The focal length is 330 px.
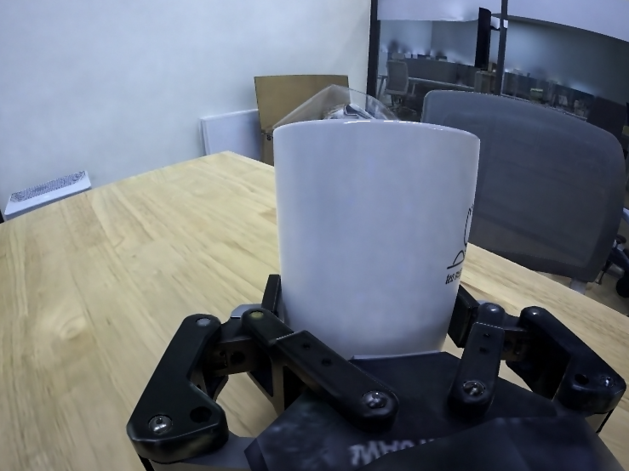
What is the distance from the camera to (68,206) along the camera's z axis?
373mm

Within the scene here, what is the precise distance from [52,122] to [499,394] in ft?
4.877

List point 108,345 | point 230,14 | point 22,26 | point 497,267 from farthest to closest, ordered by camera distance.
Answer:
point 230,14, point 22,26, point 497,267, point 108,345

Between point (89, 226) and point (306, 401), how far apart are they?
36.4 cm

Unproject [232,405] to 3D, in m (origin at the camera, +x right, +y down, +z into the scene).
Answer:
(-0.044, 0.092, 0.158)

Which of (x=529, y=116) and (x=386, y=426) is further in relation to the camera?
(x=529, y=116)

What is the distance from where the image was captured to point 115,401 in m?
0.148

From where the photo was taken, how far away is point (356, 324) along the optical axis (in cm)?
10.7

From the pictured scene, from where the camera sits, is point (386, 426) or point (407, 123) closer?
point (386, 426)

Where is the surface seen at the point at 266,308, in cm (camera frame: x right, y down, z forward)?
(-1.8, 2.8, 12.3)

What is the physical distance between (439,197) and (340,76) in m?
1.938

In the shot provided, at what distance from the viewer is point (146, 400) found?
0.220 feet

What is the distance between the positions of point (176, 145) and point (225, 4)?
29.02 inches

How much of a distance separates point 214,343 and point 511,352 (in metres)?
0.114

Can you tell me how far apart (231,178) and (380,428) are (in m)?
0.430

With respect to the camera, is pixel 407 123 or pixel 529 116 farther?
pixel 529 116

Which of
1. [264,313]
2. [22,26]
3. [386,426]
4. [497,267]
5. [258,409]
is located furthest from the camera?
[22,26]

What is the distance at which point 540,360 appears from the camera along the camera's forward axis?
0.344ft

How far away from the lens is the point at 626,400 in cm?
13.3

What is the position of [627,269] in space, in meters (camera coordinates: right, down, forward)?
(1.567, 0.175, 1.111)

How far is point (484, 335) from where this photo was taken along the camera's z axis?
3.62 inches

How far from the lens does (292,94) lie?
154.3 cm

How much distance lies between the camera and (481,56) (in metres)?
1.501
